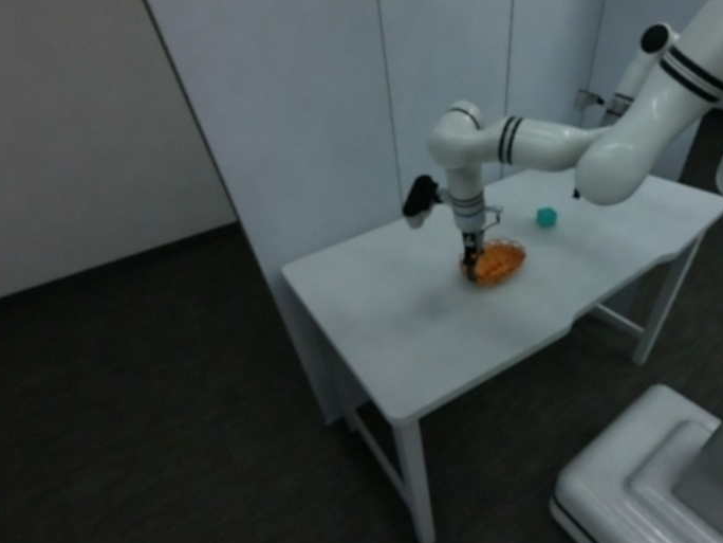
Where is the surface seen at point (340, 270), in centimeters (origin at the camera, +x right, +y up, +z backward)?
(-3.8, -0.3, -98.5)

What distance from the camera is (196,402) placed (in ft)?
5.563

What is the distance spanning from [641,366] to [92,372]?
2.456m

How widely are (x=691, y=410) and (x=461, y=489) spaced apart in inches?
28.95

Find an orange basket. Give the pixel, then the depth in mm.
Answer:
(495,265), 877 mm

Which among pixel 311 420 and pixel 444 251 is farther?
pixel 311 420

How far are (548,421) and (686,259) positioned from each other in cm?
73.5

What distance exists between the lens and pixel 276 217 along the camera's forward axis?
100.2 centimetres

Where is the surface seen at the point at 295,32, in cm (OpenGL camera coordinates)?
(-11.9, 48.3, -84.3)

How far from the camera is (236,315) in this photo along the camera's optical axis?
2132 millimetres

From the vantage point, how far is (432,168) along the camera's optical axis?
1.145 metres

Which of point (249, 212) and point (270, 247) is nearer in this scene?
point (249, 212)

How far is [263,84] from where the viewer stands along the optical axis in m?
0.861

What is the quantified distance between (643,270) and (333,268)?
763mm

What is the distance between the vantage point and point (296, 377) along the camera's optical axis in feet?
5.565

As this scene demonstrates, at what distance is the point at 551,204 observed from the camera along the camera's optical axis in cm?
108.3

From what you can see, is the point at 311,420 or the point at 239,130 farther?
the point at 311,420

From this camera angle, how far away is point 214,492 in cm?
134.9
